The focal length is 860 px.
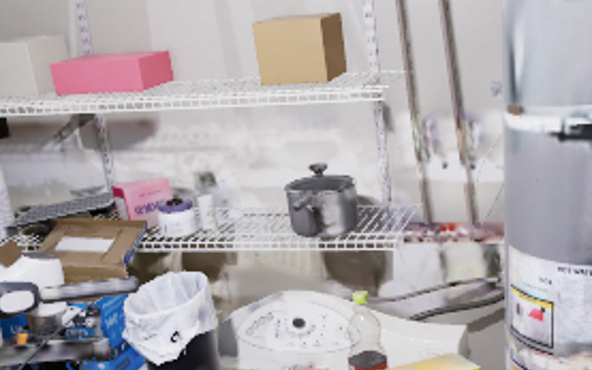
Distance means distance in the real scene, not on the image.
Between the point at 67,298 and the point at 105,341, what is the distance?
0.349ft

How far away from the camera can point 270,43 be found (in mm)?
2228

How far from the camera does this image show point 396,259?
2.476m

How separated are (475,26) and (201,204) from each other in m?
0.866

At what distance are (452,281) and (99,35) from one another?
1223mm

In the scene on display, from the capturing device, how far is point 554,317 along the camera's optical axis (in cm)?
183.9

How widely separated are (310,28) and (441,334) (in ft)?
2.716

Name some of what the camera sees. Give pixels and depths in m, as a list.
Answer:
- trash bin [178,321]: 1.950 m
- gray pot [310,223]: 2.191 m

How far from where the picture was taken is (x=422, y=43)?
2.282 metres

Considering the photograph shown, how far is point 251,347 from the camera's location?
2299 mm

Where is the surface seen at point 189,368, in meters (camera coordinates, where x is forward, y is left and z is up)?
(1.990, 0.242, -0.423)

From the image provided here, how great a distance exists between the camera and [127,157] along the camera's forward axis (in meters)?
2.685

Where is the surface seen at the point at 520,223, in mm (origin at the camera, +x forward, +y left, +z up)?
(1882, -504, -84)

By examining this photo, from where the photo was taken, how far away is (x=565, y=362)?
1845 millimetres

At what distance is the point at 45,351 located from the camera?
5.462 ft
